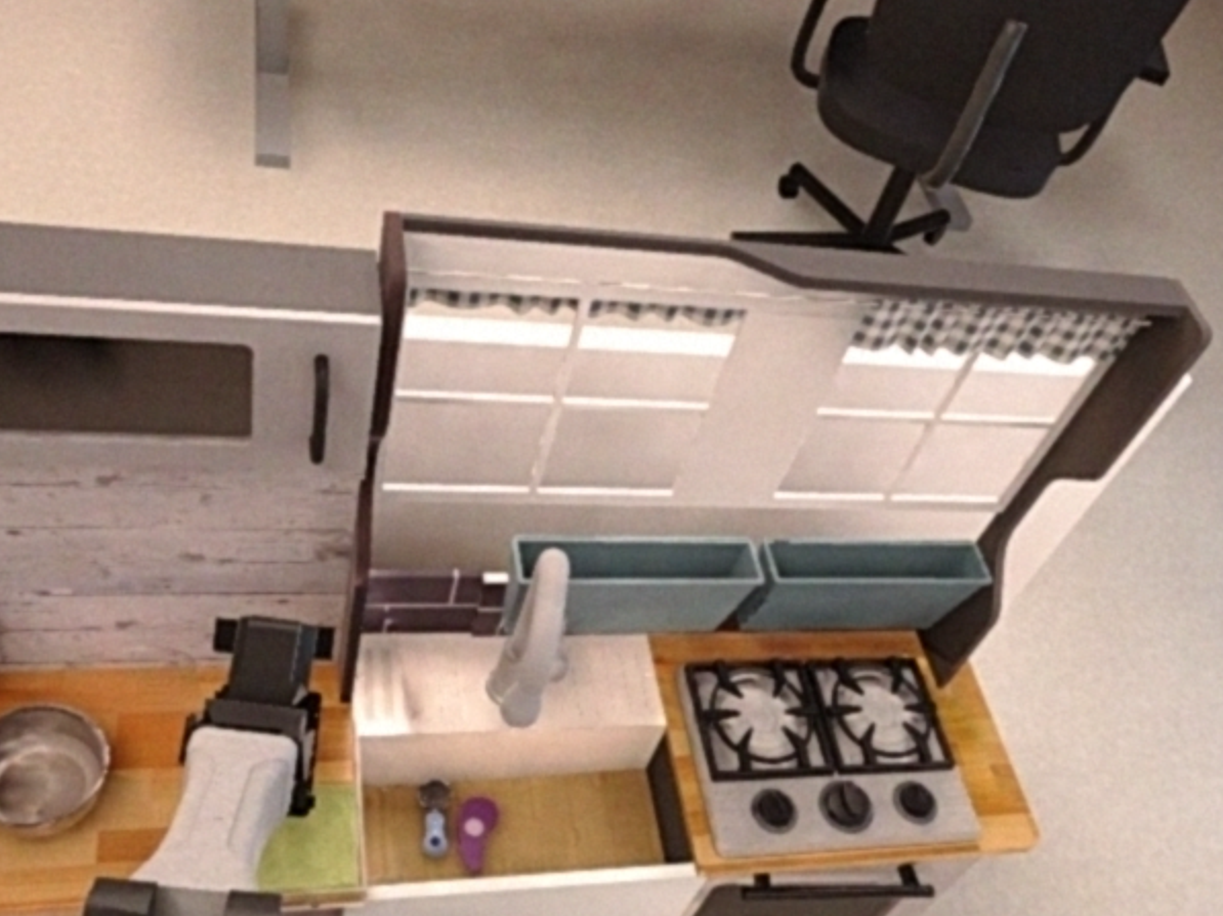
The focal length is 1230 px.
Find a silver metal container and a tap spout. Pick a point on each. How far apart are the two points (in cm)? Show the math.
Silver metal container: pixel (37, 751), depth ~ 110.3 cm
Tap spout: pixel (535, 632), depth ~ 102.0 cm
Offset across the image ~ 46.5 cm
Depth offset = 110.3 - 102.0 = 8.3 cm
Distance = sqrt(offset across the image**2 + depth offset**2) = sqrt(46.5**2 + 8.3**2) = 47.2 cm
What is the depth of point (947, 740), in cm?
132.2
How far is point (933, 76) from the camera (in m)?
2.143
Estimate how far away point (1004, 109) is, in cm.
216.8
